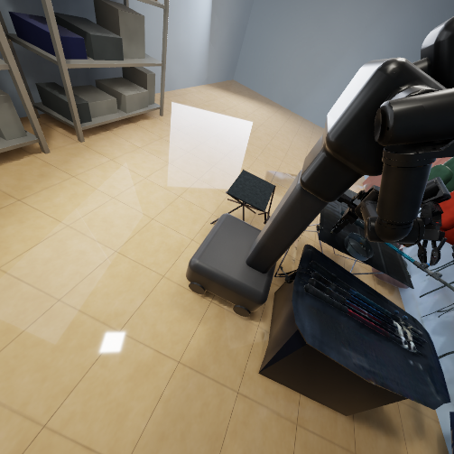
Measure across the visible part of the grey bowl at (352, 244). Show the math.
True span ≈ 16.6 cm
Edge pixels: (346, 237), (371, 258)
Span in the image = √((371 − 346)² + (258 − 237)²) = 33 px
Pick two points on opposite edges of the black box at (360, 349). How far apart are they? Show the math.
True span ≈ 60.7 cm
Edge pixels: (325, 406), (391, 302)
Span in the image = √((391 − 325)² + (406 − 302)²) = 123 px
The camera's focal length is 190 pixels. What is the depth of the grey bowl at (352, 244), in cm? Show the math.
Depth = focal length × true span / span in the image = 190 × 16.6 / 33 = 95.6 cm
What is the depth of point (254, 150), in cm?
260.5
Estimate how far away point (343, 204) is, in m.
1.33
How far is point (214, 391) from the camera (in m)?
0.86
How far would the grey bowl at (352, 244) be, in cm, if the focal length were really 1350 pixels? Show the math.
Depth = focal length × true span / span in the image = 1350 × 16.6 / 33 = 679.1 cm
